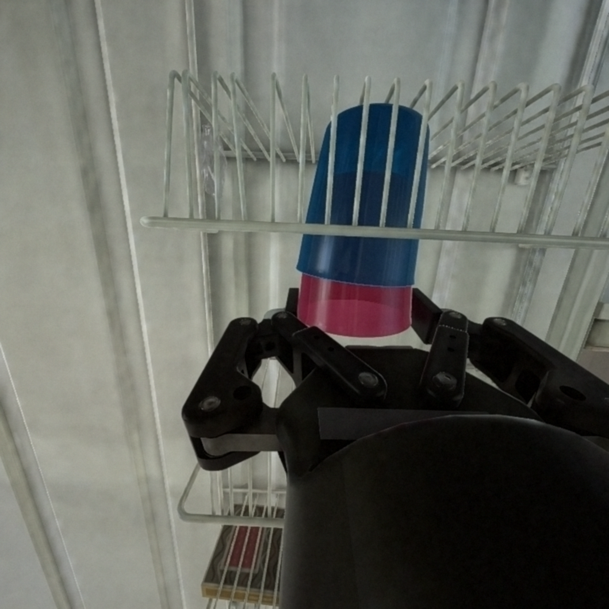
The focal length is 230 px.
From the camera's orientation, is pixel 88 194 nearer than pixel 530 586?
No

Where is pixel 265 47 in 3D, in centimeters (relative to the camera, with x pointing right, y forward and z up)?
(-3.3, 19.5, 21.8)

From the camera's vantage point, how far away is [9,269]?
245 millimetres

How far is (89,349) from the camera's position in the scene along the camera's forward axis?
0.874 feet

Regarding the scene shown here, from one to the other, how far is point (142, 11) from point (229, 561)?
0.506m

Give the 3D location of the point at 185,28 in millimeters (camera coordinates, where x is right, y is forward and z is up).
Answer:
(-96, 186, 224)

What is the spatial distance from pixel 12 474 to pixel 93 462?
12.2 centimetres

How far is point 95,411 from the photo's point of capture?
289 mm

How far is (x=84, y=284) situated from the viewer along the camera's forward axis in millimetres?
247

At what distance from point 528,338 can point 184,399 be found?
31.5cm

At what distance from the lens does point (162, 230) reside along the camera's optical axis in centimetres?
22.7

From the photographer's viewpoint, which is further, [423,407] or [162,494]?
[162,494]

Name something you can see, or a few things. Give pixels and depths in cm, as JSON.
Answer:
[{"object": "flat box", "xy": [220, 552], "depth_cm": 24.4}]

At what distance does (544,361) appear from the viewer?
0.288ft

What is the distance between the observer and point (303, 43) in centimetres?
18.9

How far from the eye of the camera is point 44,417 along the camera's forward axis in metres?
0.293

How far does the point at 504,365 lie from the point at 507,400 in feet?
0.171

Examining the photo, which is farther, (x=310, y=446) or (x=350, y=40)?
(x=350, y=40)
